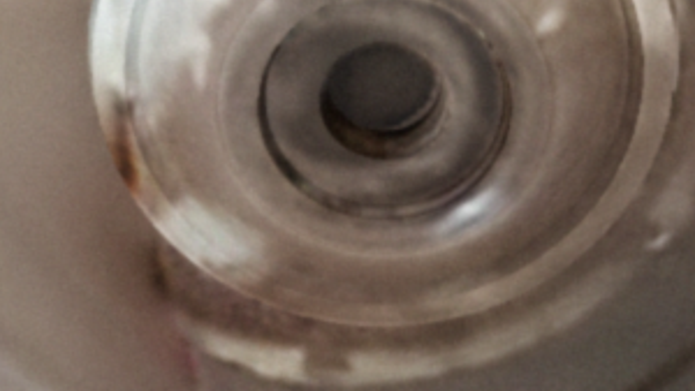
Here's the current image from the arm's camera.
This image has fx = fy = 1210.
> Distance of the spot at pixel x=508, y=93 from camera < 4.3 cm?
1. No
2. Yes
1.
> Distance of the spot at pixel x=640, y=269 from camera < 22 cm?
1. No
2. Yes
2.
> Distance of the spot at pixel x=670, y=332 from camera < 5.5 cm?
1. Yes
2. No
2.
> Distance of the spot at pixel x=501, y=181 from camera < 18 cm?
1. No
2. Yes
2.
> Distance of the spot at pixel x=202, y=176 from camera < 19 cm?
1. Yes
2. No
1.
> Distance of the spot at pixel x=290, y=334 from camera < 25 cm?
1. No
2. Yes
2.
